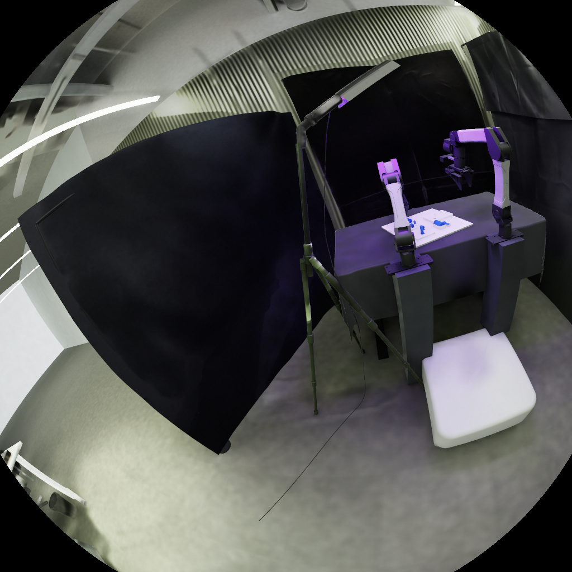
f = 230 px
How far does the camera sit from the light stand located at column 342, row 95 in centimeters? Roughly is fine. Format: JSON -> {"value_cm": 62}
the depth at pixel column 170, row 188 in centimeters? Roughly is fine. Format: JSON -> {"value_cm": 102}
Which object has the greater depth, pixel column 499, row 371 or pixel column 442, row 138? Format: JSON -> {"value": "pixel column 442, row 138"}
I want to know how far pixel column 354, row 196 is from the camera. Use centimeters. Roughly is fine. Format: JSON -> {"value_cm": 167}
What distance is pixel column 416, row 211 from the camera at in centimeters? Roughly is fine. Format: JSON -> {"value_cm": 123}
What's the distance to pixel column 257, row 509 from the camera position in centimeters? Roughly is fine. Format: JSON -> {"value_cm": 78}
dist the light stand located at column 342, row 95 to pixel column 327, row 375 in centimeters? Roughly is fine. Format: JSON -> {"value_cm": 154}
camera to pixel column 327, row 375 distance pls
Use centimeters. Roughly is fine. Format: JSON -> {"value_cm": 144}
